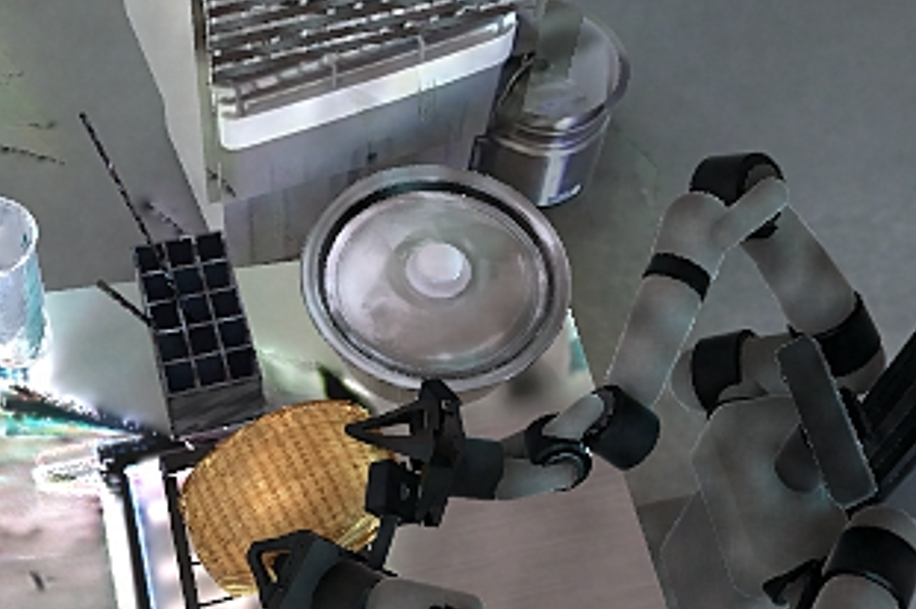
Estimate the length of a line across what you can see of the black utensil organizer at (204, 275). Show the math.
True size ~ 20.1 cm
Edge pixels: (178, 238), (222, 425)
Size in the image = sqrt((222 - 178)**2 + (425 - 238)**2) = 192 px
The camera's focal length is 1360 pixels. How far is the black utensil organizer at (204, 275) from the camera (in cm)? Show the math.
Distance = focal length * true size / size in the image = 1360 * 20.1 / 192 = 142.4 cm
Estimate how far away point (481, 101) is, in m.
2.203
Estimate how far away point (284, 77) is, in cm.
193.3
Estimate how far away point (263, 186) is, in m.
2.123
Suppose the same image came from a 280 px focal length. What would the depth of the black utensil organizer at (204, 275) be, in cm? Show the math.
Distance = focal length * true size / size in the image = 280 * 20.1 / 192 = 29.3 cm
